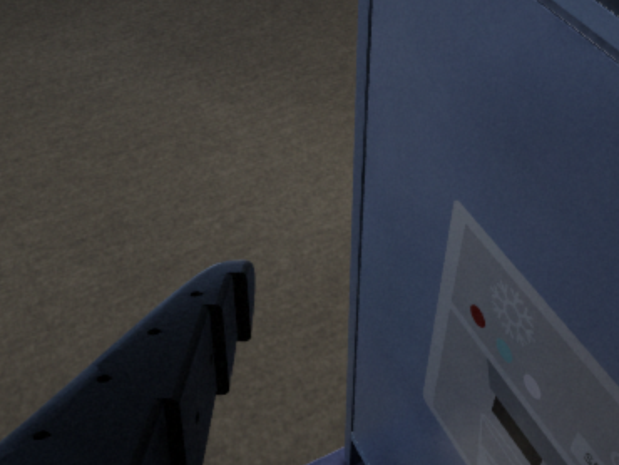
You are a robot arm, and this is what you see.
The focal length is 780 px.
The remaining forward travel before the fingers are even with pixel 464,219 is 6.5 inches.
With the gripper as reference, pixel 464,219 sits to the right.
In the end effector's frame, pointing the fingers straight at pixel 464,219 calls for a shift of 1.9 inches right and 3.0 inches down.
